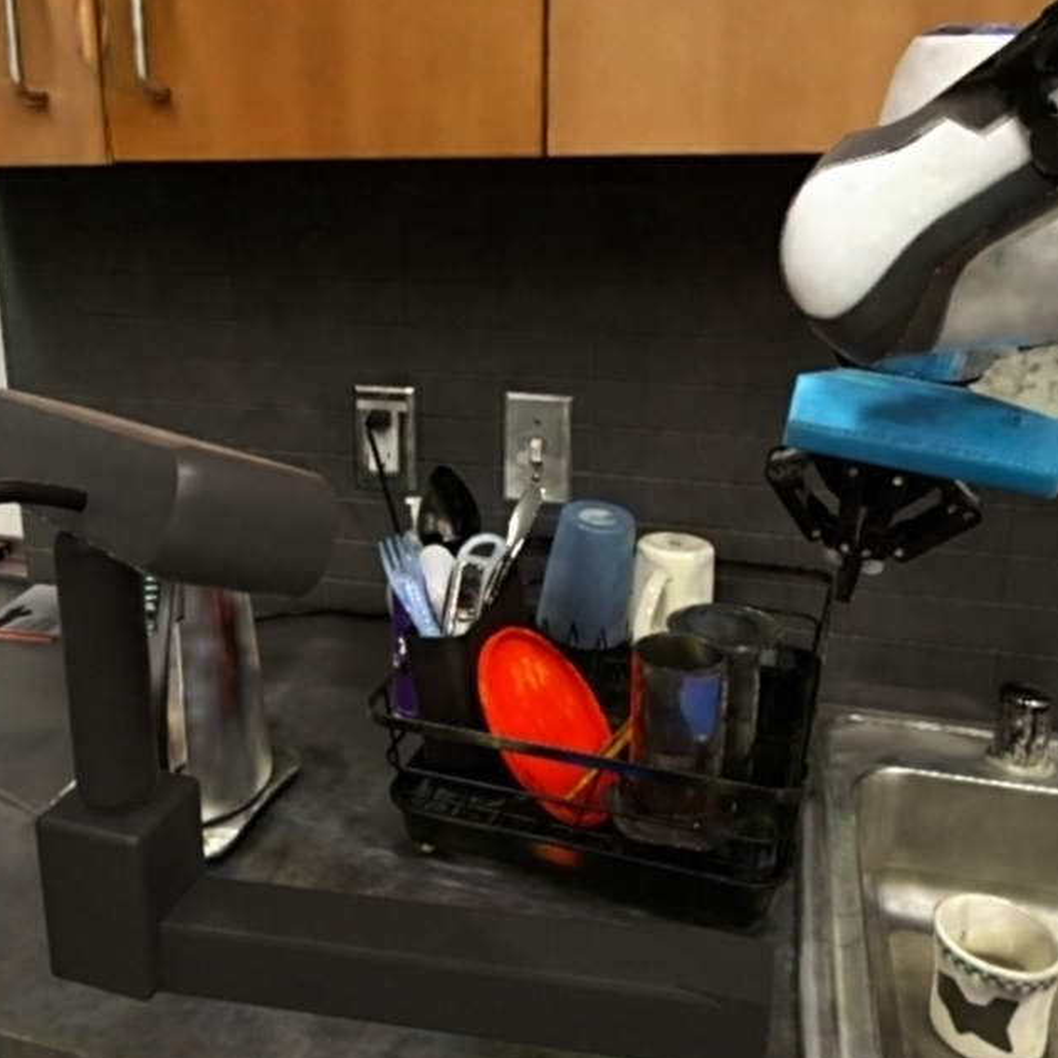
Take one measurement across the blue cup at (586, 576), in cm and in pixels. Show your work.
Actual span ≈ 14.1 cm
Edge pixels: (579, 648), (594, 500)
Apparent span = sqrt((594 - 579)^2 + (648 - 500)^2) = 149 px
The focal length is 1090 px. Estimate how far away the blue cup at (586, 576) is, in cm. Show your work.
Depth = focal length * actual span / apparent span = 1090 * 14.1 / 149 = 103.1 cm
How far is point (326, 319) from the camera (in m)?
1.148
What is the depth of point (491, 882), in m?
0.782
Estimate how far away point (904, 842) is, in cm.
92.8
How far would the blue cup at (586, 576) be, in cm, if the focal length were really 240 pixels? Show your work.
Depth = focal length * actual span / apparent span = 240 * 14.1 / 149 = 22.7 cm
